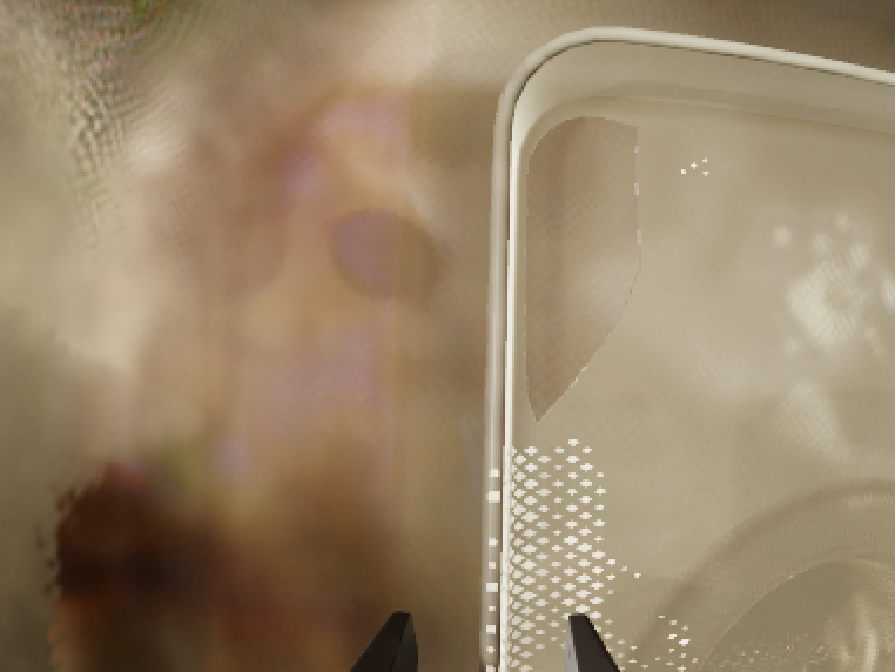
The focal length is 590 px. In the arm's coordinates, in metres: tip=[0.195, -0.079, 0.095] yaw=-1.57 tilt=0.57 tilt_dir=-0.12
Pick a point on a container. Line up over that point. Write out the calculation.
Container: at (759, 515)
Going straight down, the gripper lands at: (486, 602)
Gap right in the picture: about 0.060 m
Gap up in the picture: about 0.015 m
Picture right, in the arm's axes = (cos(yaw), sin(yaw)) = (cos(-1.57), sin(-1.57)) = (0.001, -1.000)
Picture up, in the arm's axes = (-sin(yaw), cos(yaw)) = (1.000, 0.001)
Move = gap right * picture right + gap up * picture up = 0.060 * (0.001, -1.000) + 0.015 * (1.000, 0.001) = (0.015, -0.060) m
Target = tip + move = (0.195, -0.079) + (0.015, -0.060) = (0.210, -0.139) m
Distance to move = sqrt(0.015^2 + (-0.060)^2) = 0.062 m
Lined up before the move (within 0.02 m)? 0.062 >= 0.02, so no
